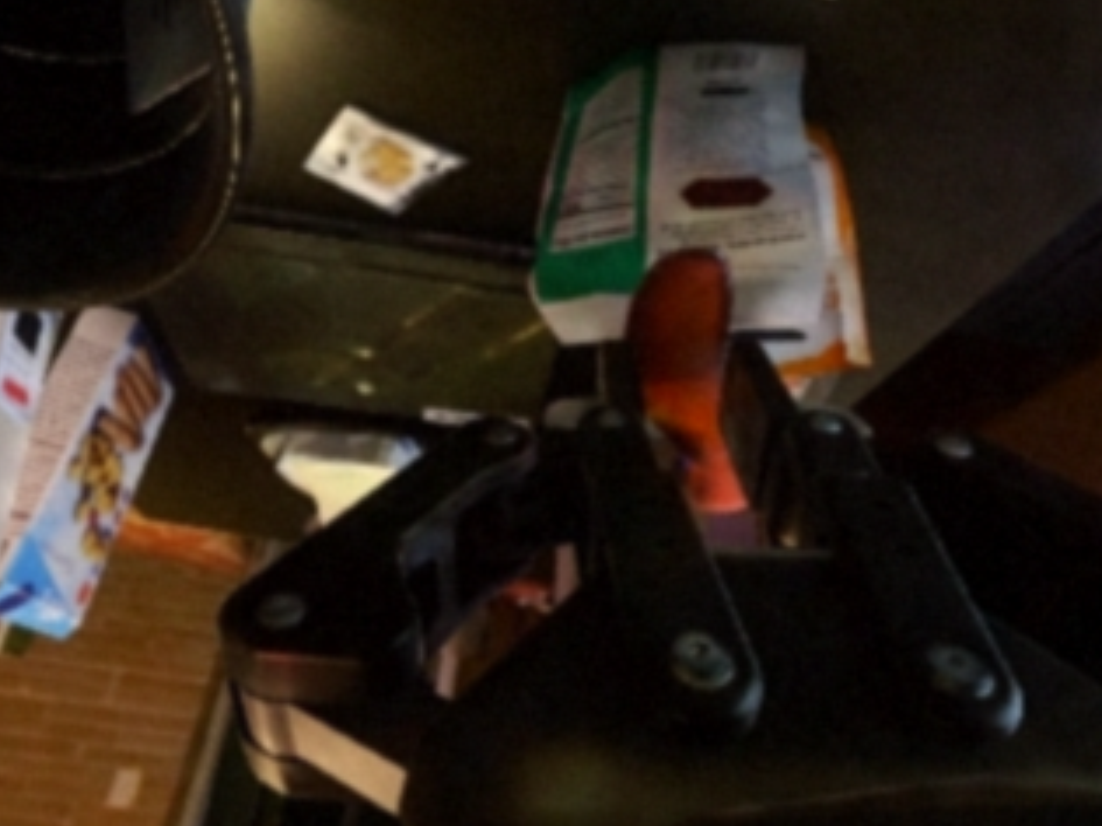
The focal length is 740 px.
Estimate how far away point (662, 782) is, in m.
0.068
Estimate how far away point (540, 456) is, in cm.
12.4
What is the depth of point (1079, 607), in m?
0.110
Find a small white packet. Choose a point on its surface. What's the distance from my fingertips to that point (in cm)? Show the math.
Where the fingertips would meet: pixel (678, 375), depth ~ 17.0 cm
Small white packet: pixel (365, 145), depth ~ 53.2 cm
Forward = object depth - fingertip depth = 53.2 - 17.0 = 36.2 cm
Right of the fingertips ~ -15.1 cm
Down from the fingertips ~ -19.6 cm
Straight-line distance = sqrt(forward**2 + right**2 + down**2) = sqrt(36.2**2 + (-15.1)**2 + (-19.6)**2) = 43.8 cm
